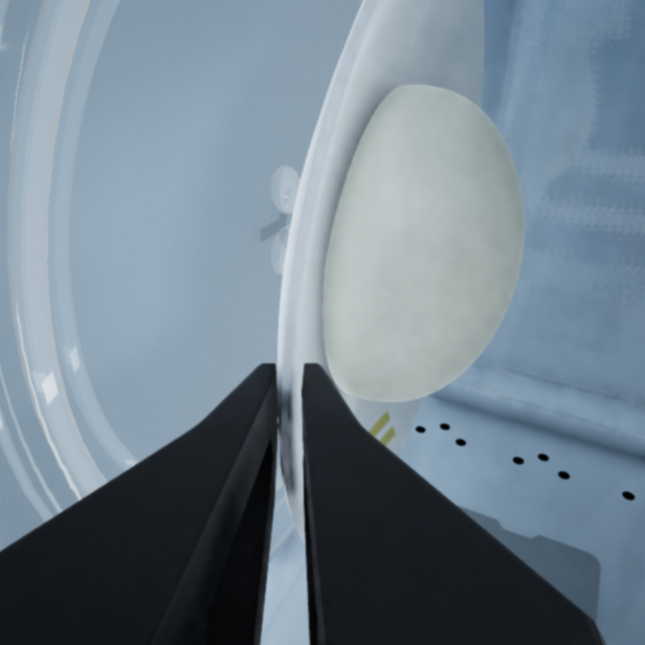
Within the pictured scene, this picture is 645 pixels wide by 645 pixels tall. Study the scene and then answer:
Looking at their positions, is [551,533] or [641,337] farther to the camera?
[641,337]

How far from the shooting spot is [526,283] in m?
0.305

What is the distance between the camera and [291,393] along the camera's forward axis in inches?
3.77

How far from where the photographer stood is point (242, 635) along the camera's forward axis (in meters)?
0.086

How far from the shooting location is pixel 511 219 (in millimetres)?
142

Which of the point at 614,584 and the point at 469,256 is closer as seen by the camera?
the point at 469,256

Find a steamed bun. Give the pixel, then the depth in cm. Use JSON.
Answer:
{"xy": [402, 243], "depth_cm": 12.7}

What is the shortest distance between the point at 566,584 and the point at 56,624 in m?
0.241

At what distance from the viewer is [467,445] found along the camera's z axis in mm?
309

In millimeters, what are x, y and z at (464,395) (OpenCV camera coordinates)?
(81, 41, 335)

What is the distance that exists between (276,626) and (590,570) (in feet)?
0.424

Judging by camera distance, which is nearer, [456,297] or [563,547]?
[456,297]

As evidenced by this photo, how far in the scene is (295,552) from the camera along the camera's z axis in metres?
0.244

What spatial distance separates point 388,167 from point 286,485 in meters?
0.070

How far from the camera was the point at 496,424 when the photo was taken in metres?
0.325

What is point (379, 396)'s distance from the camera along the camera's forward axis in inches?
6.07

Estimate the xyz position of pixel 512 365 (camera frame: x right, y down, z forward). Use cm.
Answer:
(10.6, 2.4, 32.8)

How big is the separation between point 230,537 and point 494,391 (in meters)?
0.283
